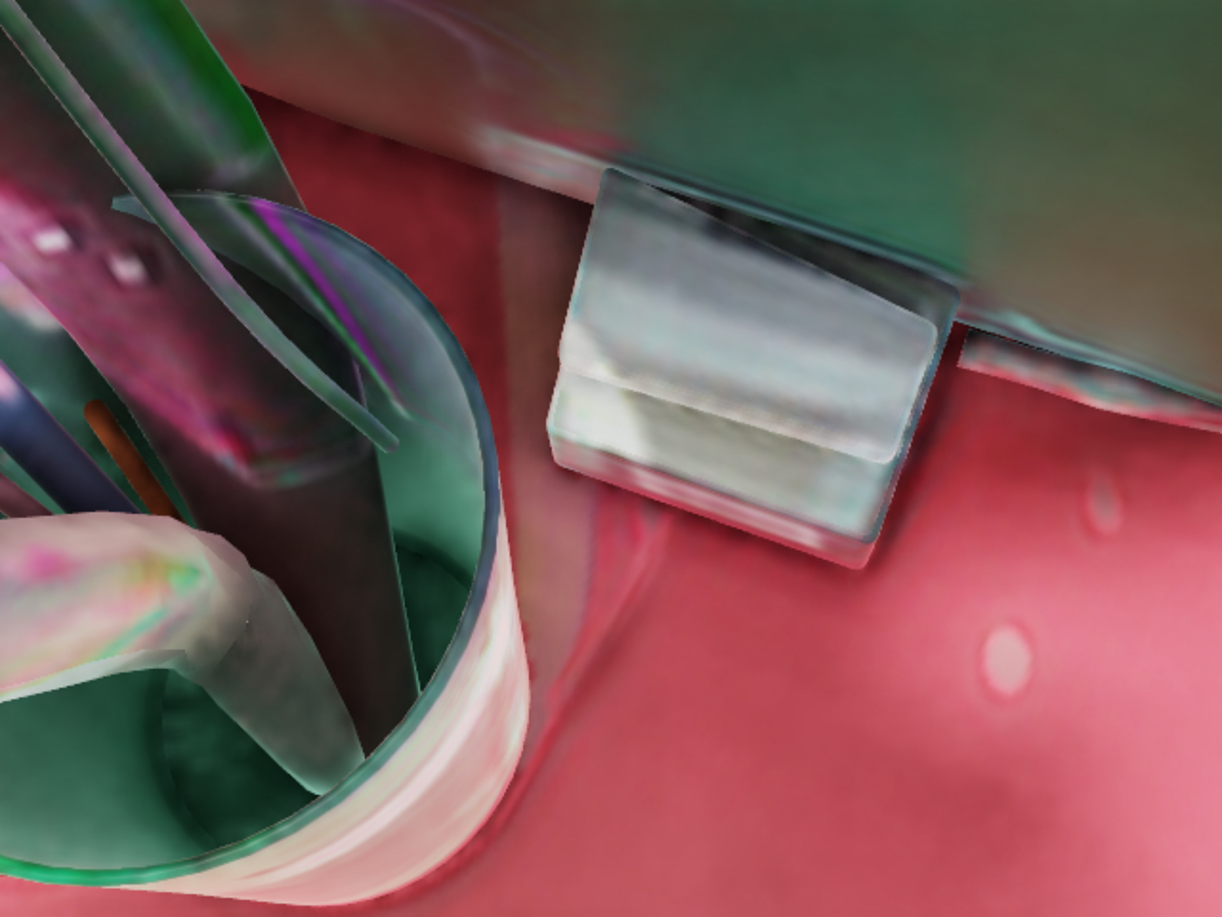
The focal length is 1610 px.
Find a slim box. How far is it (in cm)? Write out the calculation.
Pixel: (701, 298)
Endpoints: (578, 266), (925, 370)
Apparent size = √((925 − 578)² + (370 − 266)²) = 362 px
True size ≈ 5.1 cm
Distance from the camera = focal length × true size ÷ apparent size = 1610 × 5.1 ÷ 362 = 22.7 cm
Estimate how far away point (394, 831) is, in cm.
17.2
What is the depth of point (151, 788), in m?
0.222
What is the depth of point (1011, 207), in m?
0.204
